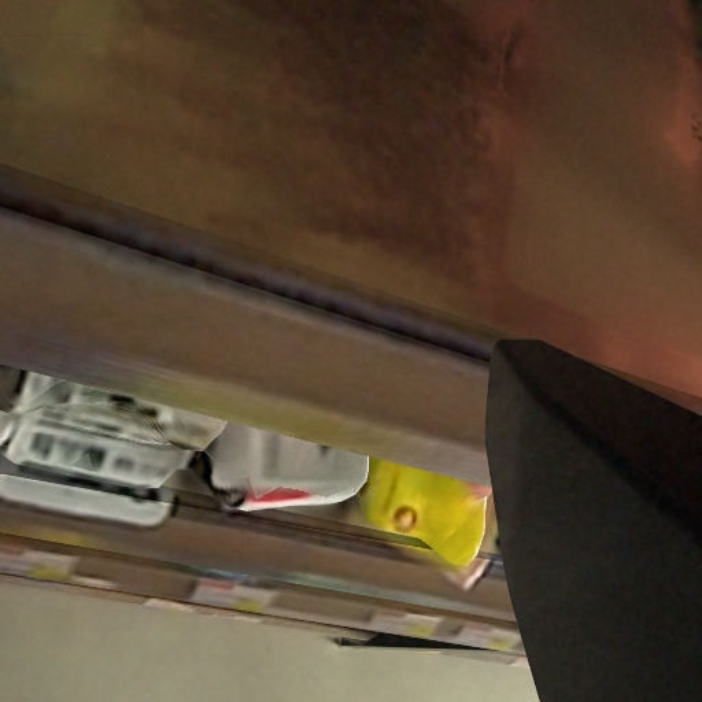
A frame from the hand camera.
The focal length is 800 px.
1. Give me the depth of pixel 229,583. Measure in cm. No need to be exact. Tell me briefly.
Somewhere near 70 cm.
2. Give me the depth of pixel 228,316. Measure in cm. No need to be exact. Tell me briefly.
Somewhere near 17 cm.
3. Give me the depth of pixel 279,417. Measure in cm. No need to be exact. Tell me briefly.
Somewhere near 20 cm.
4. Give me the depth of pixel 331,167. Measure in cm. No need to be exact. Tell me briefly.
Somewhere near 19 cm.
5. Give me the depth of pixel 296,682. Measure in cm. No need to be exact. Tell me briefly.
Somewhere near 121 cm.
